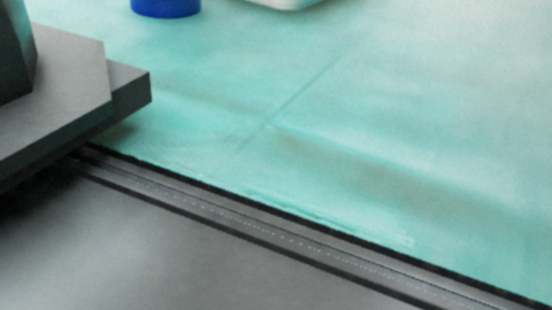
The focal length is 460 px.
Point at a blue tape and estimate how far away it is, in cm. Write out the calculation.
Pixel: (166, 9)
Opposite edges: (130, 1), (201, 4)
Span in pixels = sqrt((201 - 130)**2 + (4 - 1)**2) = 71 px
True span ~ 7.1 cm
Distance from the camera = focal length * true span / span in pixels = 460 * 7.1 / 71 = 46.0 cm
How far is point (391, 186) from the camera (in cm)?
26.6
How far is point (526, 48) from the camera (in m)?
0.467
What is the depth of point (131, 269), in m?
0.210
